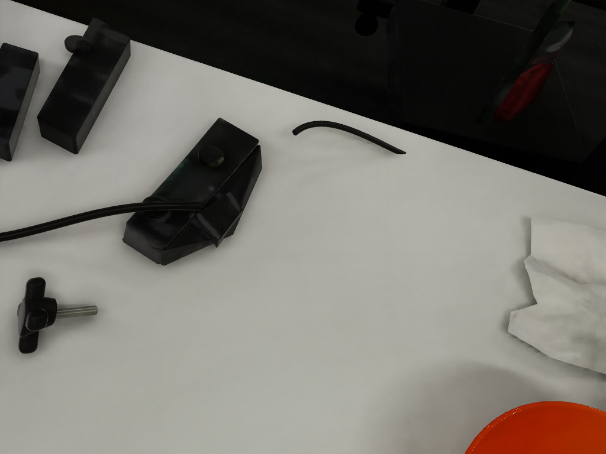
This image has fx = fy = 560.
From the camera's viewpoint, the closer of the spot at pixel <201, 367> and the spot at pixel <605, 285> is the spot at pixel <201, 367>.
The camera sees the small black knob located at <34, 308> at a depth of 32.4 cm.
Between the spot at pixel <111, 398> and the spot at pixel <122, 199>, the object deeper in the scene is the spot at pixel <122, 199>.
